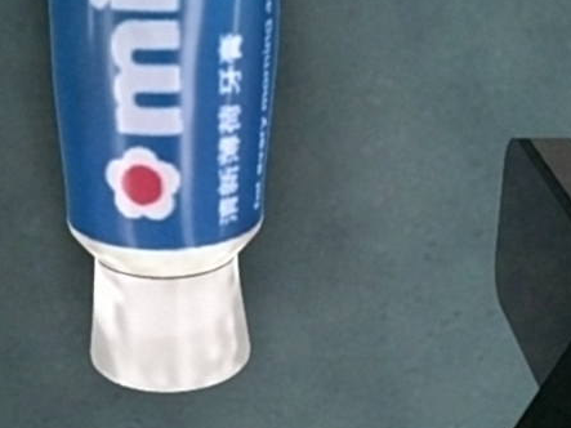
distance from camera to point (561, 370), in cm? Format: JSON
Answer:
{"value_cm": 9.0}
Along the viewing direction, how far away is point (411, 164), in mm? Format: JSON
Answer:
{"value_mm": 264}
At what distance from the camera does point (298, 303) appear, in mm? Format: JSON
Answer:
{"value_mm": 276}
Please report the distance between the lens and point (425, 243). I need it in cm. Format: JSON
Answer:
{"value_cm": 27.2}
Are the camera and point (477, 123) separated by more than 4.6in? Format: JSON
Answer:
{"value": true}
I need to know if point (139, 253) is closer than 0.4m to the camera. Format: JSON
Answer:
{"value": true}
